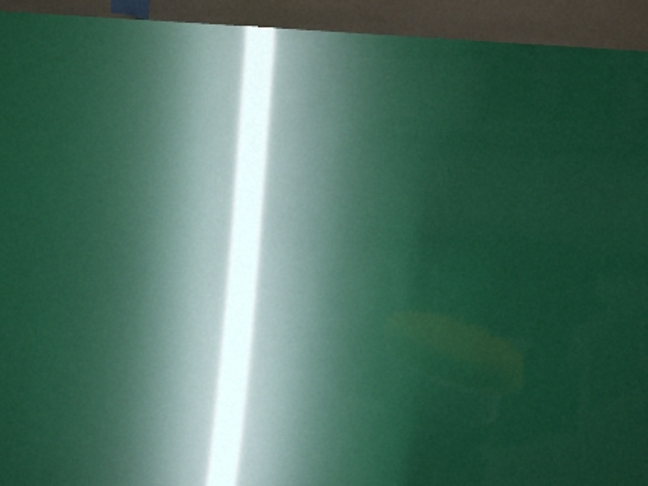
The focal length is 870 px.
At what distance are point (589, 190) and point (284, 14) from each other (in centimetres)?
10.8

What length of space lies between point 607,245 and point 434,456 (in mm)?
47

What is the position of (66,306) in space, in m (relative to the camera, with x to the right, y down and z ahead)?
(-0.049, 0.012, 0.166)

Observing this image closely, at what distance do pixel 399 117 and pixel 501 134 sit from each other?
17mm

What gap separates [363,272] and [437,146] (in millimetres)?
25

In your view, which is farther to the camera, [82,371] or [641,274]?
[82,371]

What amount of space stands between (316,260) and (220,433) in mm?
38

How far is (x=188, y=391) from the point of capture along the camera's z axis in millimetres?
163

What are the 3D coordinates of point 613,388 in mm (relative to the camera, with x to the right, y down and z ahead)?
(48, 24, 145)

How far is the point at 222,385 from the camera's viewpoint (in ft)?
0.528

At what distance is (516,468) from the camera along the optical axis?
0.150 meters

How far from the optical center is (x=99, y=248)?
16.3 centimetres

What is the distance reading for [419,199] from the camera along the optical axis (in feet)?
0.486

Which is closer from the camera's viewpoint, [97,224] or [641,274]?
[641,274]

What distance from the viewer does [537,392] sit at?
148mm

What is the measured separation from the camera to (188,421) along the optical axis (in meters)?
0.163

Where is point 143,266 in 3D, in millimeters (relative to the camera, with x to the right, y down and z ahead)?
(-33, 4, 162)

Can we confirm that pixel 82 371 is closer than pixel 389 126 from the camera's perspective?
No

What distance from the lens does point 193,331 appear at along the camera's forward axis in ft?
0.528

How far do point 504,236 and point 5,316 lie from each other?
0.096 m

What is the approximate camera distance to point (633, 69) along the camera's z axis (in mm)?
136
